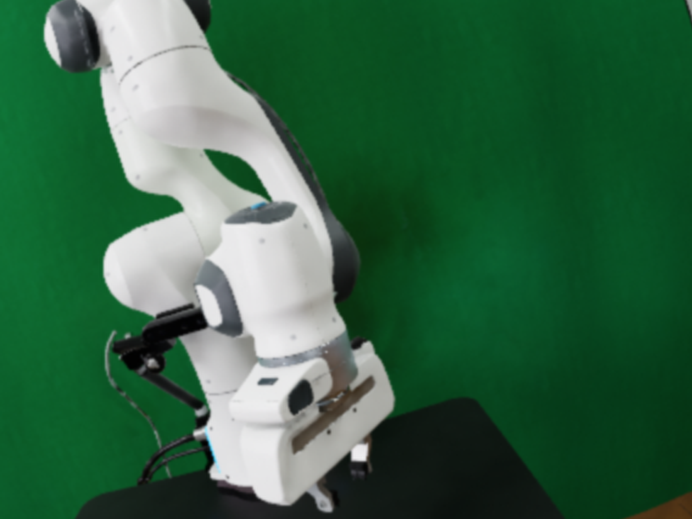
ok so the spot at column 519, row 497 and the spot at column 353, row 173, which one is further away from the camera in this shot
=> The spot at column 353, row 173
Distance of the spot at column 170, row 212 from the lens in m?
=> ~1.27 meters
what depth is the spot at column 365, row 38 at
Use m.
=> ~1.26 meters
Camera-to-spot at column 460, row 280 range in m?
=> ~1.36 meters
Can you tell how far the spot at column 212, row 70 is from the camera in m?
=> ~0.59 meters
